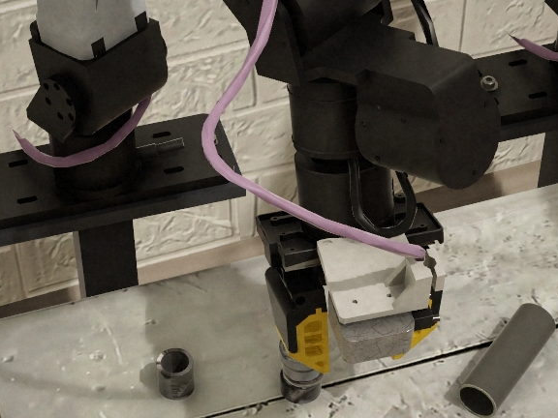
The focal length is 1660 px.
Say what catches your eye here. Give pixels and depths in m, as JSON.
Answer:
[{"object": "dark gray ring", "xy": [298, 399], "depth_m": 1.105}]

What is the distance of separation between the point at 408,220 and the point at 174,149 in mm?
323

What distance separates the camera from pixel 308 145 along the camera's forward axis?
962mm

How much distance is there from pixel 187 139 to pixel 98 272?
0.127 m

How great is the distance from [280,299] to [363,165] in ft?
0.330

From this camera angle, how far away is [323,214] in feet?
3.206

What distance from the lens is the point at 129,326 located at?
45.57 inches

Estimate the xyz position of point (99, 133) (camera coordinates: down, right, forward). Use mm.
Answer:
(-54, -127, 1175)

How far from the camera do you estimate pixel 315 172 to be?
96.6cm

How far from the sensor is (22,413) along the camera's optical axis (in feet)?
3.622

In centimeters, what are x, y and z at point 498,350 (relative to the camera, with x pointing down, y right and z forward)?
(9.4, 14.5, 110.5)

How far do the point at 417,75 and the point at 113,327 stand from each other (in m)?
0.363

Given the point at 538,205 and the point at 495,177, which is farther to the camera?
the point at 495,177

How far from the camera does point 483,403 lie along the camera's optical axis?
110.7 cm

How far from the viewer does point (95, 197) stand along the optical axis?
120.9 cm

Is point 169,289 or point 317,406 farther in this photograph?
point 169,289

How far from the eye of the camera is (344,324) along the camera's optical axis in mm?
933

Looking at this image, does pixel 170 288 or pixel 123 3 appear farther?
pixel 170 288
